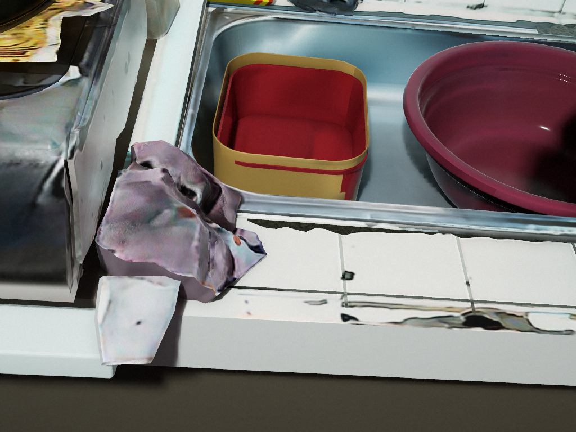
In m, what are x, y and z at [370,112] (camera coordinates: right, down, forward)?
(0.112, -0.141, 0.953)

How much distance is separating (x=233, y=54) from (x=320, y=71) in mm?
124

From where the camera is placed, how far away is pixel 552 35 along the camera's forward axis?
3.031ft

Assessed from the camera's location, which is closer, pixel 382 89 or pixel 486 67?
pixel 486 67

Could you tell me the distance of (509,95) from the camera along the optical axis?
921mm

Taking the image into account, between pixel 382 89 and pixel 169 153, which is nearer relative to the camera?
pixel 169 153

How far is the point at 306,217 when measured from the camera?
63.6cm

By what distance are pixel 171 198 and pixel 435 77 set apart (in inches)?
17.46

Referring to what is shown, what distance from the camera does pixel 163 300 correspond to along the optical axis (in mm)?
524

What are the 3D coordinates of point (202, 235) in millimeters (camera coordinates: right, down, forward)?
(-67, 16, 547)

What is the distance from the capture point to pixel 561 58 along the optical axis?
0.90m

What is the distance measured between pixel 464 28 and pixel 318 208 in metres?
0.41

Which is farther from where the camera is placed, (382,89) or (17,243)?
(382,89)

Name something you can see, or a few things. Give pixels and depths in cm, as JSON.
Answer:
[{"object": "red yellow container", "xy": [267, 186], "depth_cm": 74.1}, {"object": "purple rag", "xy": [167, 219], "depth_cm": 53.9}]

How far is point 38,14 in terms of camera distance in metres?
0.55

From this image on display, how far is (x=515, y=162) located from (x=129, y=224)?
0.54 meters

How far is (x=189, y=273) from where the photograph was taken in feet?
1.72

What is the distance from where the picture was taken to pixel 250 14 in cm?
91.0
